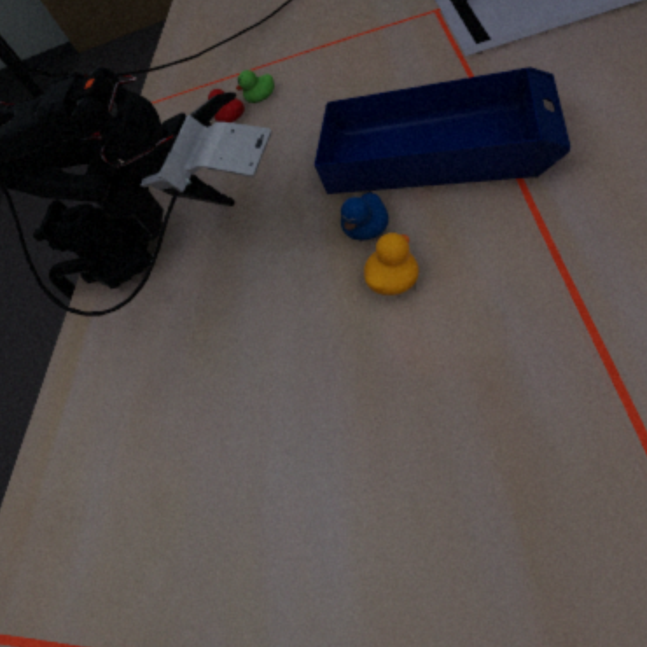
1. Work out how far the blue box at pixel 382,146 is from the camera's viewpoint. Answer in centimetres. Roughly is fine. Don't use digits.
Fifty centimetres
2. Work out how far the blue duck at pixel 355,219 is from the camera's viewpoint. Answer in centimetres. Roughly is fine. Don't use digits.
Forty-two centimetres
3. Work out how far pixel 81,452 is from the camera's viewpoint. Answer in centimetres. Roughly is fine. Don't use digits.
Forty-three centimetres
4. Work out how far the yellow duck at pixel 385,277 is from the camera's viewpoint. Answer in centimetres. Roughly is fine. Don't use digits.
Forty-one centimetres
